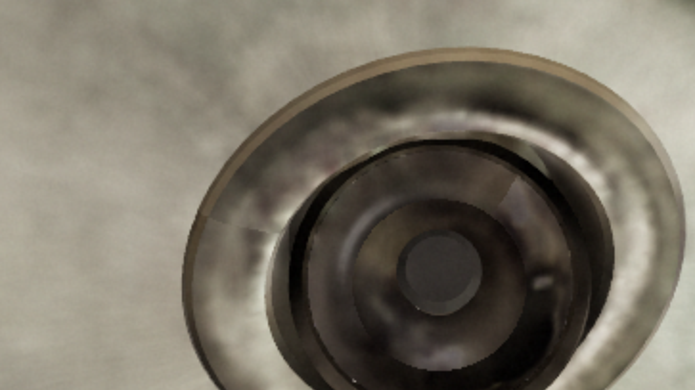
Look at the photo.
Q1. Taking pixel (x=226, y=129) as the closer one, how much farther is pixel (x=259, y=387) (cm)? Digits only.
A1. 2.4

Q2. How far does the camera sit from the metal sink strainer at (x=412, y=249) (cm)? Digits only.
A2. 10.7

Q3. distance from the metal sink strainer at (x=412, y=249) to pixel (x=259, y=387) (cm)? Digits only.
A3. 4.2

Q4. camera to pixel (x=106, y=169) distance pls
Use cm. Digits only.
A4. 8.7

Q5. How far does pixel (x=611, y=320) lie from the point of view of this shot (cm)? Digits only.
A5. 10.8

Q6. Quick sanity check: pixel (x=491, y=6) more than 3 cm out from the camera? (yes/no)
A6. Yes

